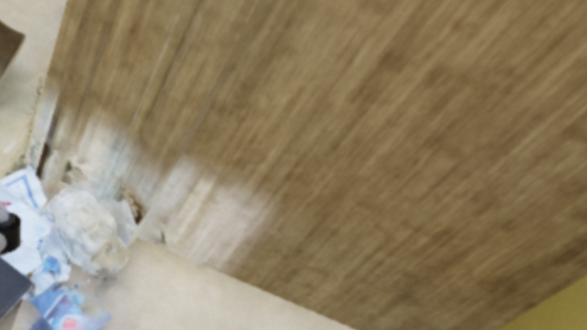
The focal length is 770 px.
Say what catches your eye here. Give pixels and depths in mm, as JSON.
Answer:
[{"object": "crumpled plastic bag", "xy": [88, 234], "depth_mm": 2161}]

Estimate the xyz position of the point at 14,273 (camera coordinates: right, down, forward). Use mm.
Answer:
(-341, 130, 900)

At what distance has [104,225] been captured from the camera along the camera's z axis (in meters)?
2.197

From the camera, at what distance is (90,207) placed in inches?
87.17

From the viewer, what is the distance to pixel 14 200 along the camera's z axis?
2247 millimetres

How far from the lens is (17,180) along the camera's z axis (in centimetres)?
227.3

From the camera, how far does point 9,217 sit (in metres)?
1.666

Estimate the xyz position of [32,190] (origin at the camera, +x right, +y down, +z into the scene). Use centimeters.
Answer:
(-79.6, 7.6, 225.7)

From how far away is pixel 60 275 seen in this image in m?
2.165

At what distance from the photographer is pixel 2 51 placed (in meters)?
2.270

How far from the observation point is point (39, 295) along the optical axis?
2.120 metres
